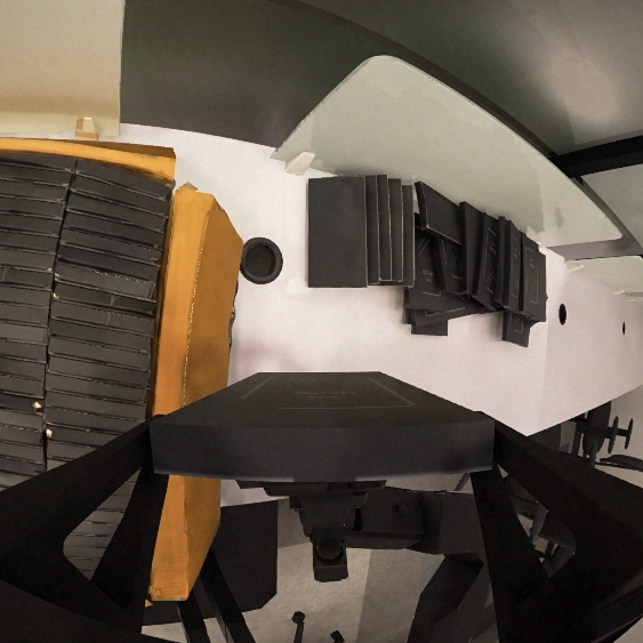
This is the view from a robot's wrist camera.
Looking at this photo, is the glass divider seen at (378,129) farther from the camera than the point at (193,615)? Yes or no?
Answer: no
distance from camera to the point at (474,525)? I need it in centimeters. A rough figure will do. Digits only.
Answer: 40
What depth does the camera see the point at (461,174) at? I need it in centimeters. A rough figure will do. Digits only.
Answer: 54
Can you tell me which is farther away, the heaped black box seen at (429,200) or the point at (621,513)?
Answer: heaped black box seen at (429,200)
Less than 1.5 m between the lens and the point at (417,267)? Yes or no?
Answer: yes
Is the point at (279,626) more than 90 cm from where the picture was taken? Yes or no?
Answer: yes
